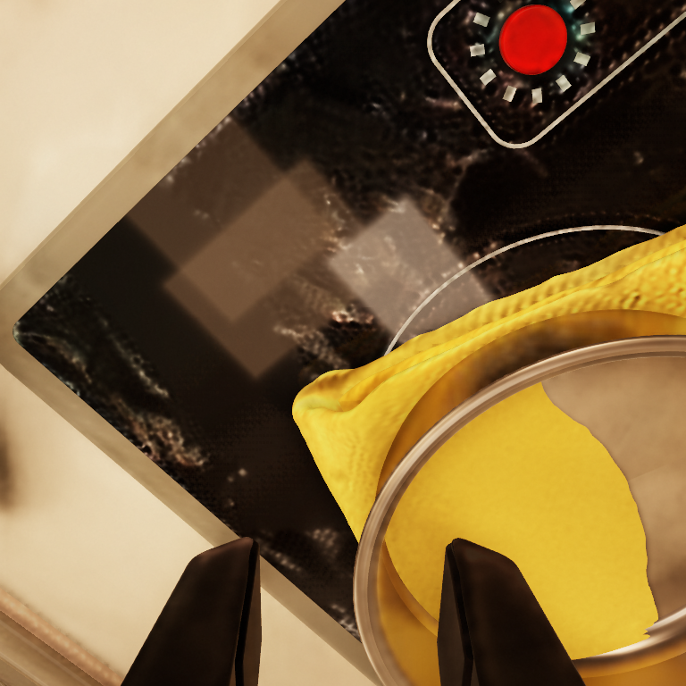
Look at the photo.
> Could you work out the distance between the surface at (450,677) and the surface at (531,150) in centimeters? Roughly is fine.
~9 cm.
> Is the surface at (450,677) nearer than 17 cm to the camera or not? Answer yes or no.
Yes.
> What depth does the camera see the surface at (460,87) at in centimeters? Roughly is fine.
~14 cm.
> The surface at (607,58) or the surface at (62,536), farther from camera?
The surface at (62,536).
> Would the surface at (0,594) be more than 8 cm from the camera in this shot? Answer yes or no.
Yes.
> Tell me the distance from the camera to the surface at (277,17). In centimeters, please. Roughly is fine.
~14 cm.
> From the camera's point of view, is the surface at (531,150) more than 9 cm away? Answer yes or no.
Yes.
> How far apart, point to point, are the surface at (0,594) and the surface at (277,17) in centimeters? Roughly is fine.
~15 cm.
